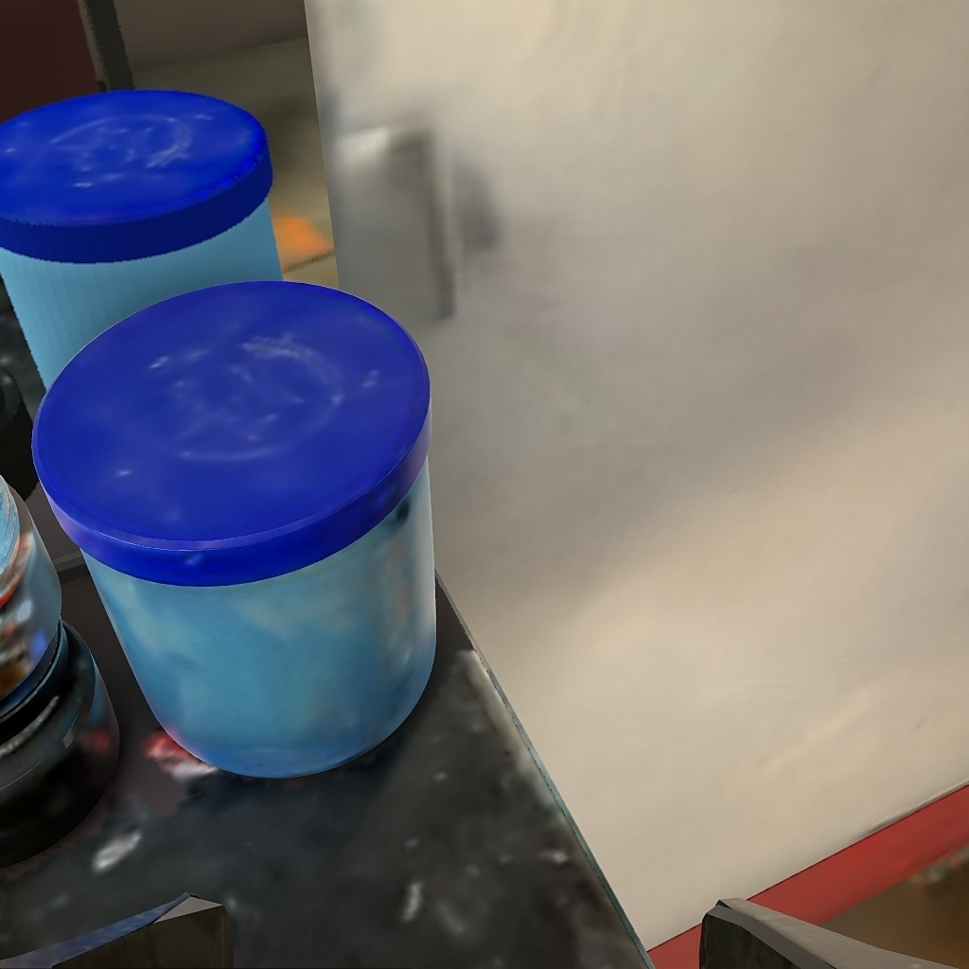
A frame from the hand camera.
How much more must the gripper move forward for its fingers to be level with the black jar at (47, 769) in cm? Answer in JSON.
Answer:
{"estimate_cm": 15.7}
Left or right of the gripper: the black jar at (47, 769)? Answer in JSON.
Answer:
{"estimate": "left"}
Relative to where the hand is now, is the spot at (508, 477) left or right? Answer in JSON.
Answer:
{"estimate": "right"}
